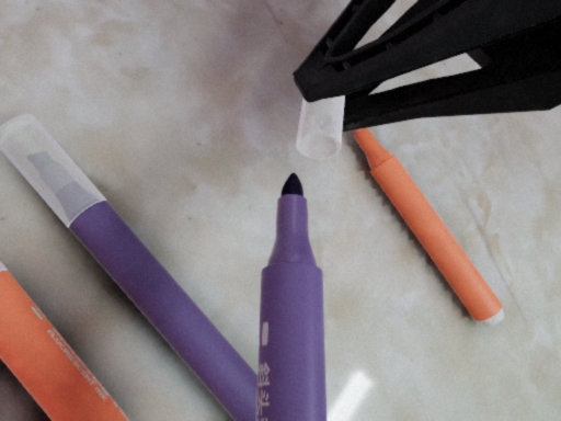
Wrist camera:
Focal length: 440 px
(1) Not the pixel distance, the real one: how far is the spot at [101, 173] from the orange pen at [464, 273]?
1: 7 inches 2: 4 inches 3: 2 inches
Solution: 1
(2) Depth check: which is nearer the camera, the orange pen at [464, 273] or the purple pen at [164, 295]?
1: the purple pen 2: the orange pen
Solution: 1
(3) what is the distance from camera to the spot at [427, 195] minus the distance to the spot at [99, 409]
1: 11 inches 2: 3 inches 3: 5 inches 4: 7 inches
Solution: 3
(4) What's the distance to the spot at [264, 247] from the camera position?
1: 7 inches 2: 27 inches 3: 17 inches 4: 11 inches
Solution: 1
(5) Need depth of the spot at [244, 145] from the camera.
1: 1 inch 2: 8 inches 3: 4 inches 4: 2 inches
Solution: 2
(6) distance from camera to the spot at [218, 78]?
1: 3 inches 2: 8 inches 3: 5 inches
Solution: 2
